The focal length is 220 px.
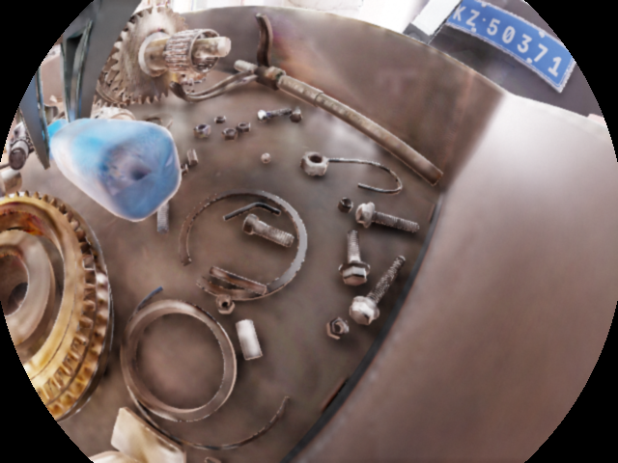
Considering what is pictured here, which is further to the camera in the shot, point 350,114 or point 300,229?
point 350,114

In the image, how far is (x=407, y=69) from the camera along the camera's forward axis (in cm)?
13.6

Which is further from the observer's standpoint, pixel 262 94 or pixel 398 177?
pixel 262 94

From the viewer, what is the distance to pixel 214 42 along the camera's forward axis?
94 mm

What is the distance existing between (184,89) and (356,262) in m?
0.253

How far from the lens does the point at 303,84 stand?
0.568 ft

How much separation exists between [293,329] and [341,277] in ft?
0.099

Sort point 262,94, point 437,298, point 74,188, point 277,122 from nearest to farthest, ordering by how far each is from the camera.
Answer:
1. point 437,298
2. point 74,188
3. point 277,122
4. point 262,94

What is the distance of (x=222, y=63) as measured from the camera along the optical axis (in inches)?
9.06

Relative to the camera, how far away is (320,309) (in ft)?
0.264

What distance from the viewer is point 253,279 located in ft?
0.269

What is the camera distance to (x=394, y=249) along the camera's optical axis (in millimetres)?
105

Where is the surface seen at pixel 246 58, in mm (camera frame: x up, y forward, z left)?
(222, 209, 80)

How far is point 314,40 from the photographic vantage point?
160 mm

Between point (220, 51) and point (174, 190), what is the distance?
0.423 feet

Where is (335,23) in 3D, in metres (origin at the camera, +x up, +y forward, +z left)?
(0.197, 0.139, -0.025)

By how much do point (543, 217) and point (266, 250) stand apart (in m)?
0.092

